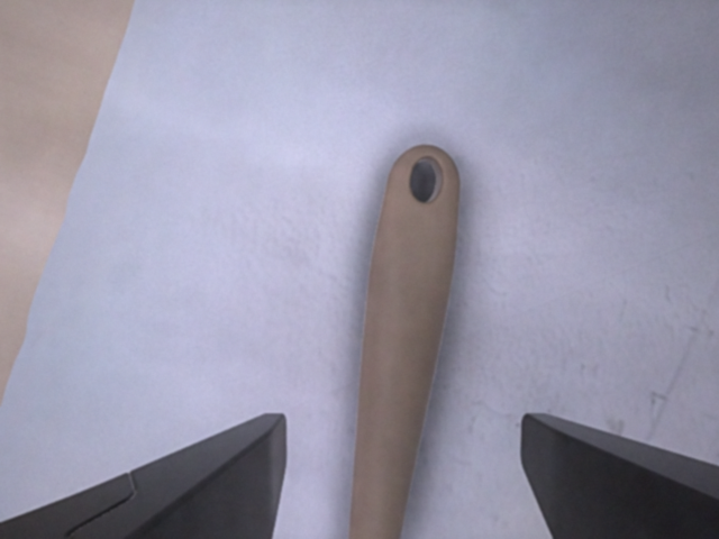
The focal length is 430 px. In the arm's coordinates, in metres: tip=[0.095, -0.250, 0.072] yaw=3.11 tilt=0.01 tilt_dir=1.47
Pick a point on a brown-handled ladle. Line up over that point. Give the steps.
Brown-handled ladle: at (383, 455)
Spot straight below the gripper: (390, 383)
Offset right in the picture ≈ -0.001 m
Offset up in the picture ≈ -0.020 m
Picture right, in the arm's axes = (cos(yaw), sin(yaw)) = (cos(3.11), sin(3.11)) = (-1.000, 0.032)
Picture up, in the arm's axes = (-sin(yaw), cos(yaw)) = (-0.032, -1.000)
Move = offset right × picture right + offset up × picture up = -0.001 × (-1.000, 0.032) + (-0.020) × (-0.032, -1.000) = (0.002, 0.020) m
New position = tip + move = (0.095, -0.250) + (0.002, 0.020) = (0.097, -0.230) m
Length of the move = √(0.002² + 0.020²) = 0.02010 m
Lined up before the move (within 0.02 m)? 0.02010 ≥ 0.02, so no
